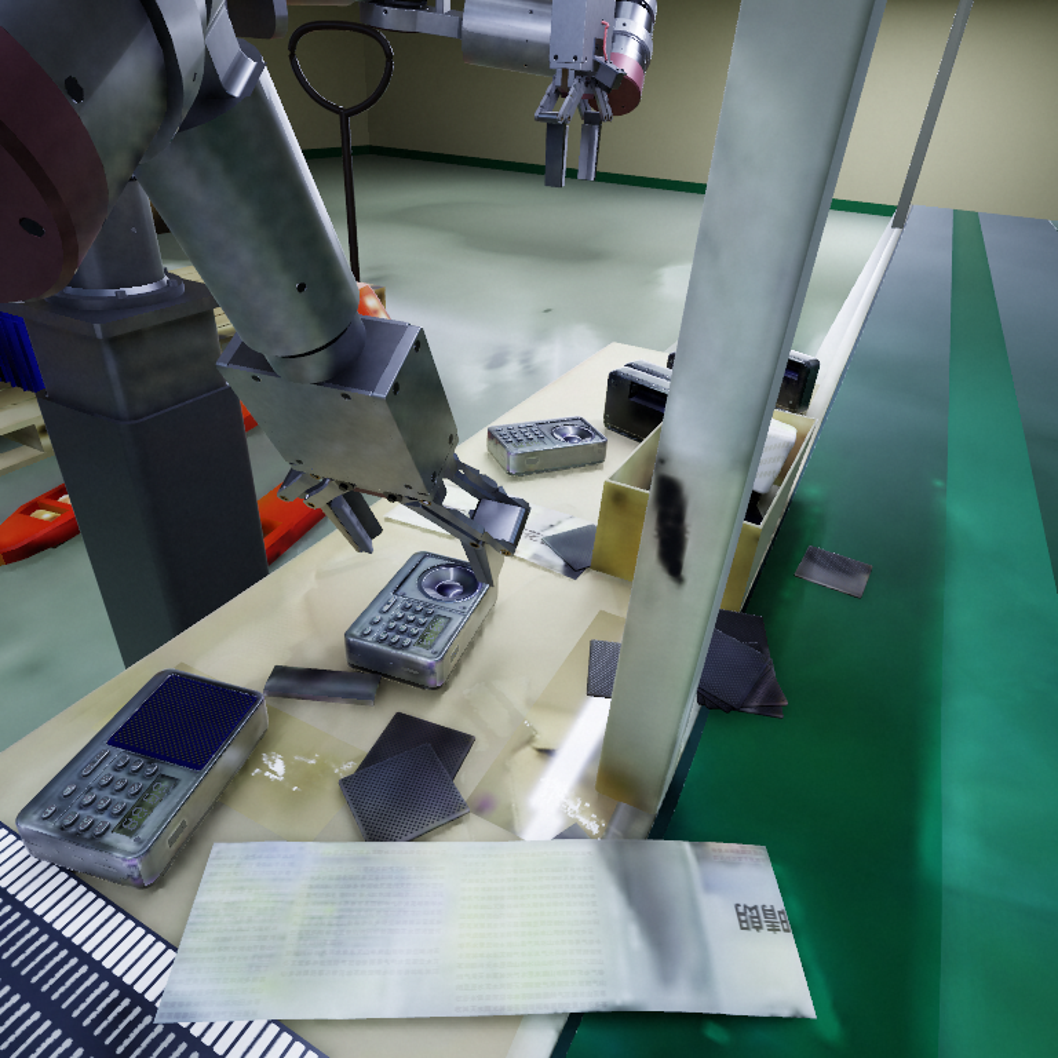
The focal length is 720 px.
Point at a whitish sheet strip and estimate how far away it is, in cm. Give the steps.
Location: (540, 931)
Edge pixels: (183, 932), (790, 927)
Apparent size = sqrt((790 - 183)**2 + (932 - 927)**2) = 607 px
True size ~ 28.0 cm
Depth = focal length * true size / apparent size = 720 * 28.0 / 607 = 33.2 cm
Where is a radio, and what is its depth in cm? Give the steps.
Location: (554, 448)
Edge pixels: (490, 453), (607, 438)
Apparent size = sqrt((607 - 490)**2 + (453 - 438)**2) = 118 px
True size ~ 12.0 cm
Depth = focal length * true size / apparent size = 720 * 12.0 / 118 = 73.2 cm
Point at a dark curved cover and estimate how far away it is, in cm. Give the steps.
Location: (362, 683)
Edge pixels: (267, 680), (377, 690)
Apparent size = sqrt((377 - 267)**2 + (690 - 680)**2) = 110 px
True size ~ 7.0 cm
Depth = focal length * true size / apparent size = 720 * 7.0 / 110 = 45.8 cm
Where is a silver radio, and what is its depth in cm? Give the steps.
Location: (445, 605)
Edge pixels: (377, 594), (466, 649)
Apparent size = sqrt((466 - 377)**2 + (649 - 594)**2) = 105 px
True size ~ 7.3 cm
Depth = focal length * true size / apparent size = 720 * 7.3 / 105 = 50.1 cm
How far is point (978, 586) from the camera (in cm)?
59.8
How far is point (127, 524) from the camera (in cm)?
83.3
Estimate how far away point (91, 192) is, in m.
0.140
